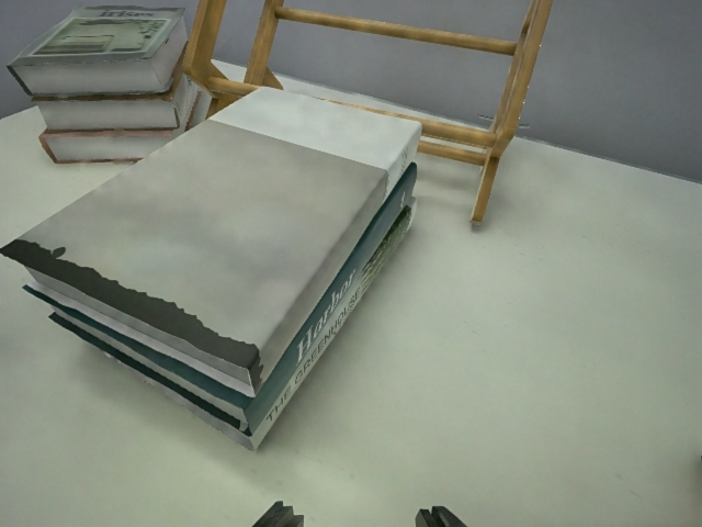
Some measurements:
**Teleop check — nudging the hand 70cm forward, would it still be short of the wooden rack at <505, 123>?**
Nope.

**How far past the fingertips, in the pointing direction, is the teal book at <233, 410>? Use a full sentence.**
Looking down the gripper's axis, the fingertips are behind the teal book at <233, 410> by 9.5cm.

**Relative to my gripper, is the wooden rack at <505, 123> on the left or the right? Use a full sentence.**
Measured against the claw, the wooden rack at <505, 123> lies right.

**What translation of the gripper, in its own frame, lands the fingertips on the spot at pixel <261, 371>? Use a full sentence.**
The fingertips will meet the spot at pixel <261, 371> after a gripper-frame move of 4.9cm to the left, 3.1cm down and 8.2cm forward.

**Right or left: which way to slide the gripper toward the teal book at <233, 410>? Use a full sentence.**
Horizontally, the teal book at <233, 410> is offset from the gripper to the left.

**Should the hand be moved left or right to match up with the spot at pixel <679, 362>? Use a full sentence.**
To line up with the spot at pixel <679, 362>, the gripper must shift right.

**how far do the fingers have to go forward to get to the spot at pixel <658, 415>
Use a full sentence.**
Looking down the gripper's axis, the fingertips are behind the spot at pixel <658, 415> by 13.9cm.

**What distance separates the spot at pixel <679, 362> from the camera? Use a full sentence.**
The depth of the spot at pixel <679, 362> is 31.2cm.

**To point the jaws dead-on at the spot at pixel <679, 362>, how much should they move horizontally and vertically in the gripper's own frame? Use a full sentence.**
To center the spot at pixel <679, 362> on the tool axis, the gripper moves 26.7cm to the right and 11.1cm down.

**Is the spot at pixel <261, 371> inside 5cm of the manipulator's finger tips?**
Nope.

